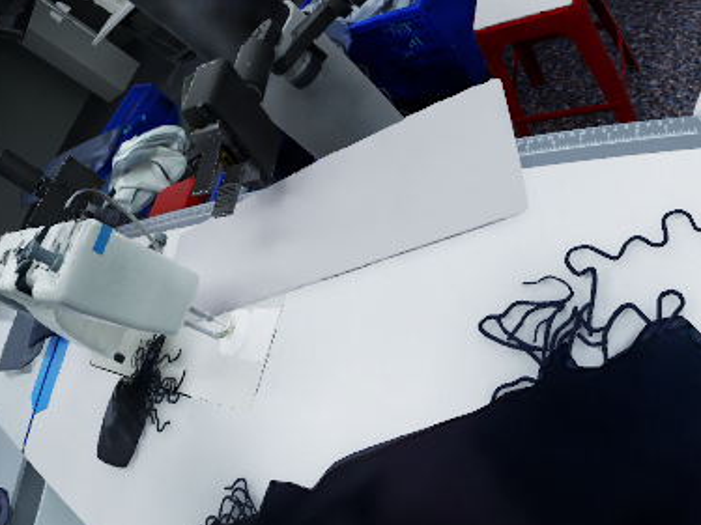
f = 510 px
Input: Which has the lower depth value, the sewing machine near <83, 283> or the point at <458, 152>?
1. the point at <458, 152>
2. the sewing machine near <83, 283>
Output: 2. the sewing machine near <83, 283>
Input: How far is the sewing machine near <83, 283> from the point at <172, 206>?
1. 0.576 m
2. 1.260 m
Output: 2. 1.260 m
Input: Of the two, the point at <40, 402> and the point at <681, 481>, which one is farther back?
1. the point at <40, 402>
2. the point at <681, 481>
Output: 1. the point at <40, 402>
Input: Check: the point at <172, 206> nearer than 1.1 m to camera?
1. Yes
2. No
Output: 2. No
